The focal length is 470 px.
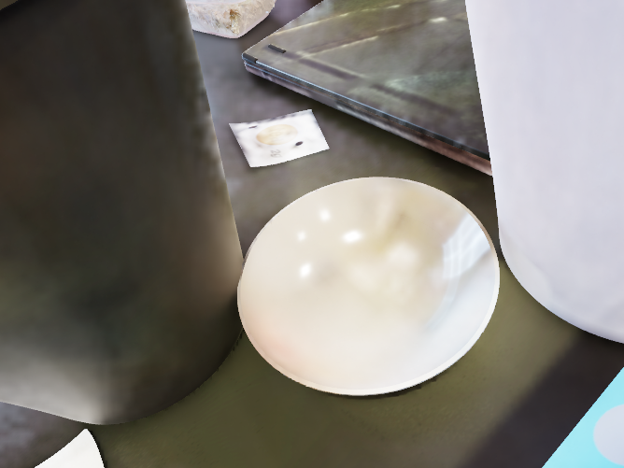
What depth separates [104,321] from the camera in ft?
0.717

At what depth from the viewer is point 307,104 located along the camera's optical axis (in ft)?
1.749

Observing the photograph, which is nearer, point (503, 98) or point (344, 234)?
point (503, 98)

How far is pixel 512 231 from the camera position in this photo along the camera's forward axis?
29.3 cm

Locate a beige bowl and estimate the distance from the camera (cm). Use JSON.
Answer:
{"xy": [304, 300], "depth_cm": 34.6}

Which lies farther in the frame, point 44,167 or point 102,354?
point 102,354

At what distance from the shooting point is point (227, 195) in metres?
0.291

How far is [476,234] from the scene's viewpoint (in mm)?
312

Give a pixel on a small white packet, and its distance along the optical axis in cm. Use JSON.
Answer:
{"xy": [269, 134], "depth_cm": 50.5}

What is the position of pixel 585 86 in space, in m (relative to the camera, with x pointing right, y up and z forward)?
(0.101, 0.054, 0.173)

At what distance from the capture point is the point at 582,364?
0.942 ft

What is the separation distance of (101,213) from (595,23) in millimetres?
187

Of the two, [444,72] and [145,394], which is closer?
[145,394]

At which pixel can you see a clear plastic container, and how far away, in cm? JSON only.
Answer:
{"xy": [250, 10], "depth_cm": 66.7}

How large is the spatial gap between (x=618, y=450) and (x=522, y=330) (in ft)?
0.640

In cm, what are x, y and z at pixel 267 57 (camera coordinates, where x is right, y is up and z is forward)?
(-5.5, 21.9, 57.6)

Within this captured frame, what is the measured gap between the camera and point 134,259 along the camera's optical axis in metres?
0.208

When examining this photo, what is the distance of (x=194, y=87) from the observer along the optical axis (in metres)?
0.218

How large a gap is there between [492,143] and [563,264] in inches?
3.03
